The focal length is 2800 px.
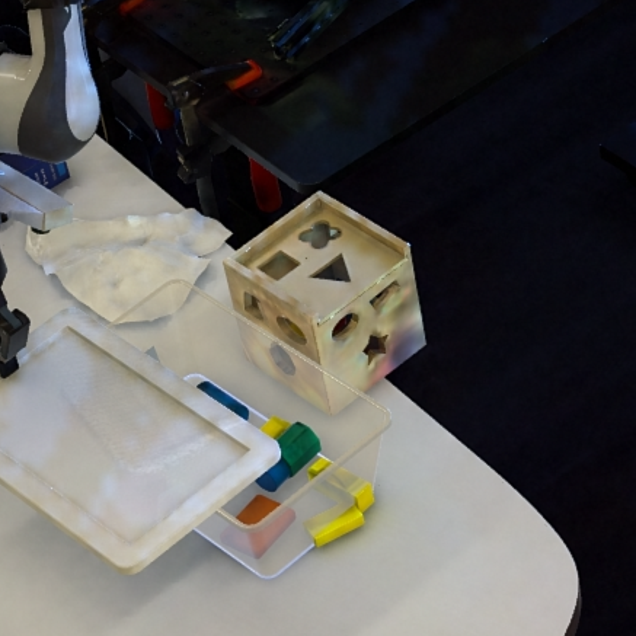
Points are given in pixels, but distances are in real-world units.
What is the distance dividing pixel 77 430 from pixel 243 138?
0.436 m

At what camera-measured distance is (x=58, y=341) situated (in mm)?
2881

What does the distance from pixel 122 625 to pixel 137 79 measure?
1102mm

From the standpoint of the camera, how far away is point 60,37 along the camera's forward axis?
2657 millimetres

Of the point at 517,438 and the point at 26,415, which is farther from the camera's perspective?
the point at 517,438

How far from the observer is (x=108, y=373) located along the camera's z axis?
9.298ft

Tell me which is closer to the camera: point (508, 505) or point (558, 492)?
point (508, 505)

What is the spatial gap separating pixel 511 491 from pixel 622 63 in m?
1.778

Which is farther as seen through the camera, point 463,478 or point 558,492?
point 558,492

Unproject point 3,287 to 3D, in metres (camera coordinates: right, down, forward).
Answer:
(-0.354, -0.034, 3.160)

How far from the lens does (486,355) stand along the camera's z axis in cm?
404.0

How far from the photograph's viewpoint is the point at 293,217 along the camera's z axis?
2.954 m

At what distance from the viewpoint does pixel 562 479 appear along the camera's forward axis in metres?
3.844

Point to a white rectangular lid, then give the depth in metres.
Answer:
(48, 425), 2.793 metres

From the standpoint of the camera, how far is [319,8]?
10.298 feet

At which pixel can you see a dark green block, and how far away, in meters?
(300, 446), 2.860 meters

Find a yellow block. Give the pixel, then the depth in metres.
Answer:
(342, 524), 2.799 metres

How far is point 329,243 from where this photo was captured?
2.932 metres

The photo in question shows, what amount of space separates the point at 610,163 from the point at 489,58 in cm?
115.6

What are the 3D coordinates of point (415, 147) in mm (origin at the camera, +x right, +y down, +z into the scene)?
(153, -267, 4400)
